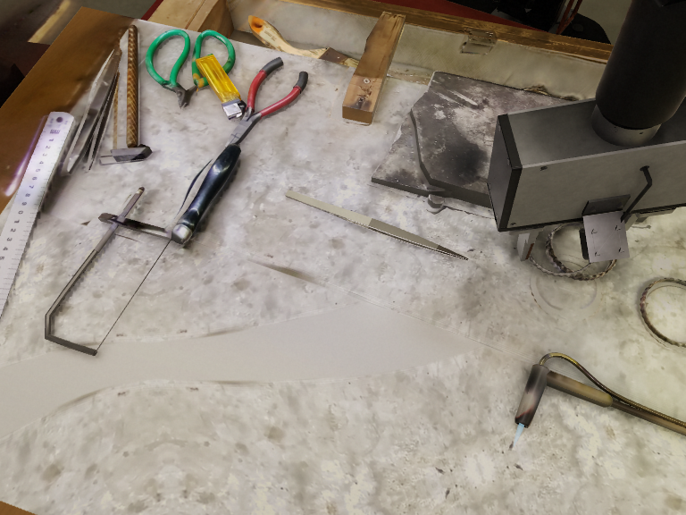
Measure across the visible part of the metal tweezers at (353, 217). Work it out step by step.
True size ≈ 19.0 cm
Edge pixels: (286, 192), (468, 260)
Apparent size = √((468 − 286)² + (260 − 192)²) = 194 px
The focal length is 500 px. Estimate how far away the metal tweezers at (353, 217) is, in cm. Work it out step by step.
Distance from the camera = focal length × true size ÷ apparent size = 500 × 19.0 ÷ 194 = 49.0 cm
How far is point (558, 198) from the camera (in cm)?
33.4
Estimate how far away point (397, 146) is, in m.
0.517
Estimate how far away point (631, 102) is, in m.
0.261
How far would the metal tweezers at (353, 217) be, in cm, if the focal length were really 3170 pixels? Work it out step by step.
Distance from the camera = focal length × true size ÷ apparent size = 3170 × 19.0 ÷ 194 = 310.5 cm
